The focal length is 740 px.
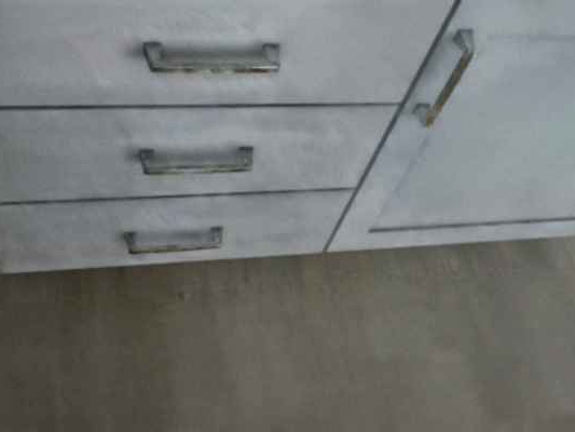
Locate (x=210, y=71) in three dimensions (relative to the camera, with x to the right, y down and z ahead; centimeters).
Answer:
(-8.2, -15.5, 78.9)

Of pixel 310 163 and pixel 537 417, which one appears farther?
pixel 537 417

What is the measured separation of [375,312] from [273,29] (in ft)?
2.36

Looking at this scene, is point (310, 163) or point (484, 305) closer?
point (310, 163)

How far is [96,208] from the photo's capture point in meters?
1.03

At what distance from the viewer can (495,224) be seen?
132.8cm

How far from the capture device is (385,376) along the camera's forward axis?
1.32m

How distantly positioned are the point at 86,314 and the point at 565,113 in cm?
82.8

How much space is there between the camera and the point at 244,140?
96.0 centimetres

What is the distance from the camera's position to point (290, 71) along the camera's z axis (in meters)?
0.86

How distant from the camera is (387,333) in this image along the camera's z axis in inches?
53.67

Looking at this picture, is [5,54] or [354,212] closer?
[5,54]

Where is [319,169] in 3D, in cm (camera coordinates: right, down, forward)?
(4.6, -6.7, 105.3)

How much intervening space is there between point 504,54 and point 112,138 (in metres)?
0.50

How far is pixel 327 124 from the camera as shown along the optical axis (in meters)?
0.97

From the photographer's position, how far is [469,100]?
1.00m

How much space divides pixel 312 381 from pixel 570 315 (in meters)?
0.56
